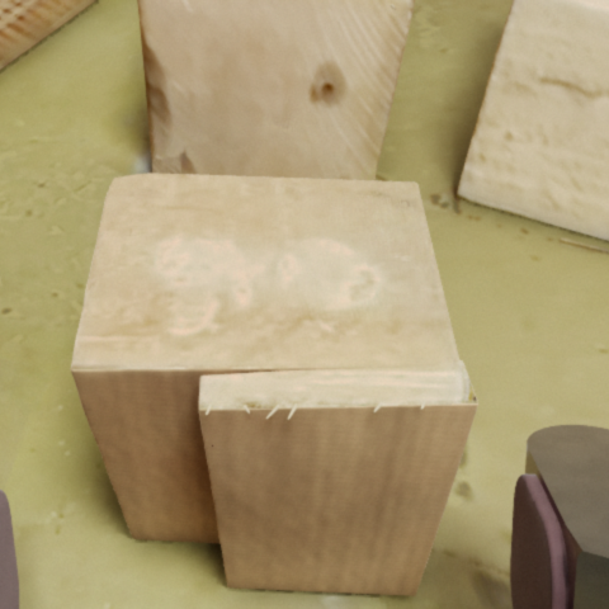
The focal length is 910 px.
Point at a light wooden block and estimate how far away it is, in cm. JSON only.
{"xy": [236, 319], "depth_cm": 18.0}
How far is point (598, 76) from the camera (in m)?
0.27
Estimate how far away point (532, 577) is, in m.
0.15
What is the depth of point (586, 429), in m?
0.17
